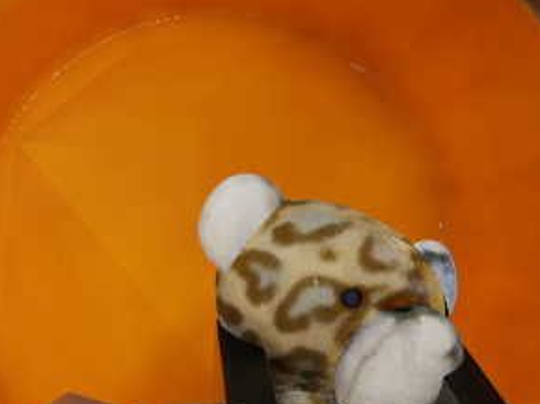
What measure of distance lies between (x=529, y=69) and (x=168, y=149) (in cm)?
8.4

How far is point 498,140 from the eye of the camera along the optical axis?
0.251 m

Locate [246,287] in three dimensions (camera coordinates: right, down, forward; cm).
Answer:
(-0.4, 1.3, 15.3)

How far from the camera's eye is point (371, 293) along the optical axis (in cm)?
15.0

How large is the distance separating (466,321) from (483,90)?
57 millimetres

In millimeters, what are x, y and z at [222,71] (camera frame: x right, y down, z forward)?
(-12, -32, 251)

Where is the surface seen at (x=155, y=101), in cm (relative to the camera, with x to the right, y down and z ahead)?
(-2.8, -2.4, 24.6)

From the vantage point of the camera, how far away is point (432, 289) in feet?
0.517

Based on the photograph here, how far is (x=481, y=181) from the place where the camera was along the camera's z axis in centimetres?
25.7

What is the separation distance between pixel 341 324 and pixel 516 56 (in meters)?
0.112

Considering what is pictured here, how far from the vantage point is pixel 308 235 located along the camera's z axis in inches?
6.03

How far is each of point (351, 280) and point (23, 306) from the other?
108mm

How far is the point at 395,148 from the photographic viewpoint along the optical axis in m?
0.265

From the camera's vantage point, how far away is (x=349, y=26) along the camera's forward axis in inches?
9.98

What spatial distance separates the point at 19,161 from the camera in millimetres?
234

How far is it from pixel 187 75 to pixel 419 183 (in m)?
0.066

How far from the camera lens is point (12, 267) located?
0.761ft
